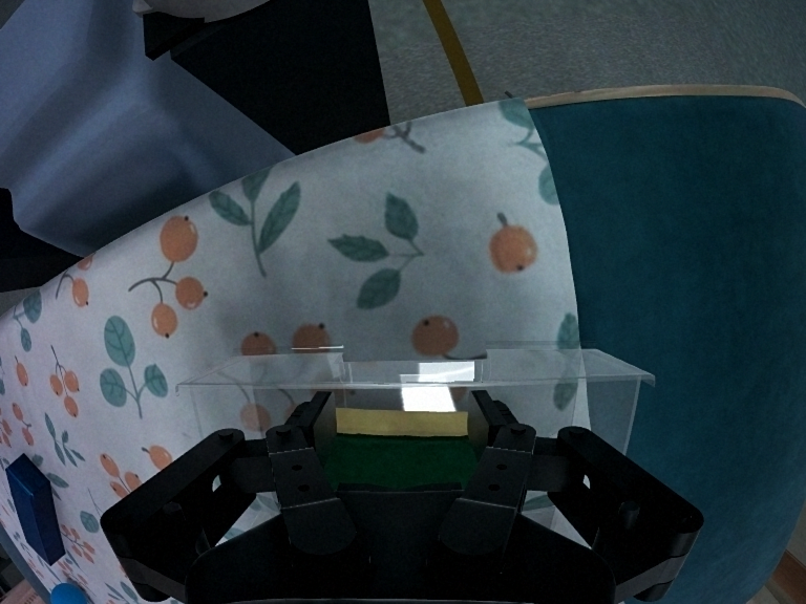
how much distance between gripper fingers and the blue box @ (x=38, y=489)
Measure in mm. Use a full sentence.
The gap from the gripper tips to the blue box @ (x=38, y=489) is around 419 mm.
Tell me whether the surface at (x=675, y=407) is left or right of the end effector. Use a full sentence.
The surface at (x=675, y=407) is positioned to the gripper's right.
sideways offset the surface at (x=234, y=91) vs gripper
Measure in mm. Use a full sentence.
The lateral shift required before the jaws line up with the surface at (x=234, y=91) is 144 mm left.
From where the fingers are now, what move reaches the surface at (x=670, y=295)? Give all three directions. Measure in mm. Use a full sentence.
The three-part move needed to put the fingertips on the surface at (x=670, y=295) is 167 mm right, 48 mm up and 40 mm forward.
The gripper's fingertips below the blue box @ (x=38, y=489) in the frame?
No.
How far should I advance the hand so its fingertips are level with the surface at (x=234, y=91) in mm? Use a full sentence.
The fingertips would draw even with the surface at (x=234, y=91) after a forward move of 128 mm.
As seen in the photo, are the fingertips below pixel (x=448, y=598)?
No.
